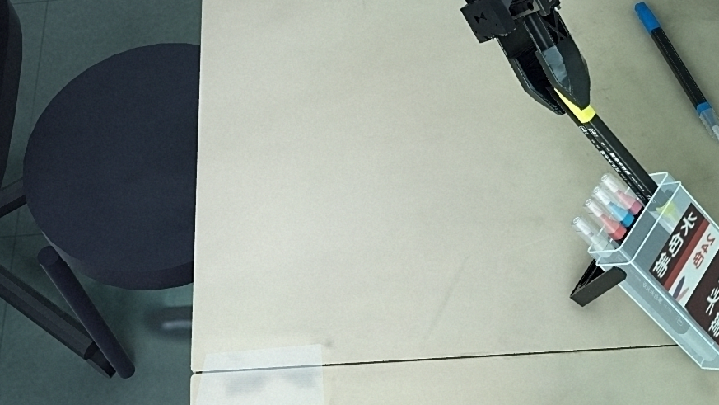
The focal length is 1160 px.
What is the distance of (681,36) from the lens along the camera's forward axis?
40.40 inches

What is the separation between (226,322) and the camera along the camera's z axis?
0.927m

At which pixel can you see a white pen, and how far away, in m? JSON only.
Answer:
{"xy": [585, 233], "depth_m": 0.824}

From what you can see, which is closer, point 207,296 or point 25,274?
point 207,296

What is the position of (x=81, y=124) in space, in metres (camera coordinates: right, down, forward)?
(-0.358, -0.101, 1.481)

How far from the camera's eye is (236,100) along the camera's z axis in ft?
3.395

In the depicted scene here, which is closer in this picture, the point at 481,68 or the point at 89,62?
the point at 481,68

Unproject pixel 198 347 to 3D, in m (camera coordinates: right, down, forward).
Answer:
(-0.128, 0.115, 0.919)

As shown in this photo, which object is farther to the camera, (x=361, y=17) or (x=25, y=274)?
(x=25, y=274)

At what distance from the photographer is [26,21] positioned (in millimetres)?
2128

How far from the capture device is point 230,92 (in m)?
1.039

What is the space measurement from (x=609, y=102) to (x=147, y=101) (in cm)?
69.4

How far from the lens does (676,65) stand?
0.998 meters

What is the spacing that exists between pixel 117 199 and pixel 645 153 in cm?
69.8

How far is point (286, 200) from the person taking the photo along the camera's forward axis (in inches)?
38.52

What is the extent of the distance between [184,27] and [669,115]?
4.146ft

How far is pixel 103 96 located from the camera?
1501mm

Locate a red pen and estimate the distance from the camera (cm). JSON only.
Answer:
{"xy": [618, 234], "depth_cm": 83.7}

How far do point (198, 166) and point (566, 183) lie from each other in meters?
0.312

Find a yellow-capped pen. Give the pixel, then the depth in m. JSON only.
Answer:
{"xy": [595, 121], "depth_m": 0.821}
